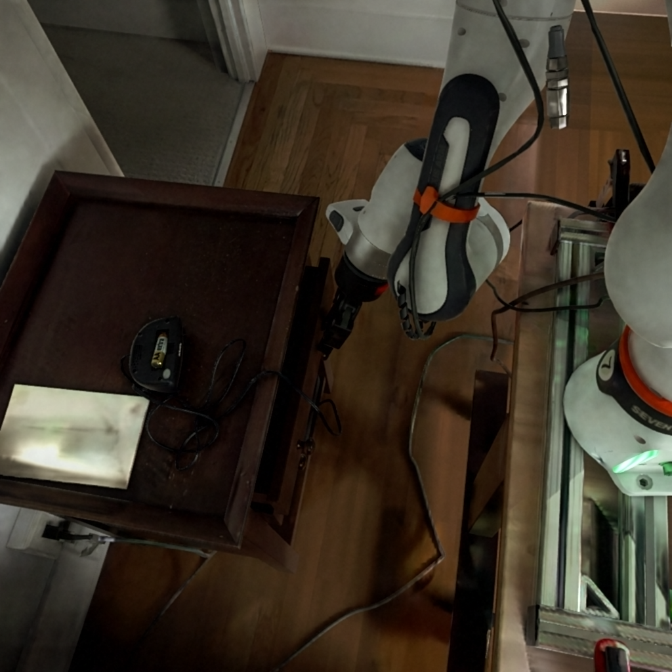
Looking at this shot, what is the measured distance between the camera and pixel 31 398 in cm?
85.2

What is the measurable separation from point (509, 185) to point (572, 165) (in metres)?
0.191

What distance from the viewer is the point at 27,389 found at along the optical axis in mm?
857

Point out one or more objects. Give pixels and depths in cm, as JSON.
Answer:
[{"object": "cream notebook", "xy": [104, 437], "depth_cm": 82.4}]

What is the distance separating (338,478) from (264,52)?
1380 millimetres

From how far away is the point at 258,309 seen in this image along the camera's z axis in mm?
897

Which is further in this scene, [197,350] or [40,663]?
[40,663]

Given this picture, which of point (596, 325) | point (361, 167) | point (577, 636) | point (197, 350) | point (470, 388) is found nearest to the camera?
point (577, 636)

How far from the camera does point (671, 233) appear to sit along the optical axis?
1.177ft

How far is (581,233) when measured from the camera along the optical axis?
0.803 meters

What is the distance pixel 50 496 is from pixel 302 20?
1641 mm

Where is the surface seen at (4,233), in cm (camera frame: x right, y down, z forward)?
(-49.8, -15.3, 95.0)

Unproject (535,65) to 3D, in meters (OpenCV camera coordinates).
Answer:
(0.185, -0.250, 0.585)

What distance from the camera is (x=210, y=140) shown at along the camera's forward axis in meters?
1.906

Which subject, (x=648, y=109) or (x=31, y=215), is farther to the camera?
(x=648, y=109)

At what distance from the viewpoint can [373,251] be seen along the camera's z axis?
2.588 feet

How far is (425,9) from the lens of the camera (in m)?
1.800

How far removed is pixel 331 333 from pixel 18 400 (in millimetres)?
430
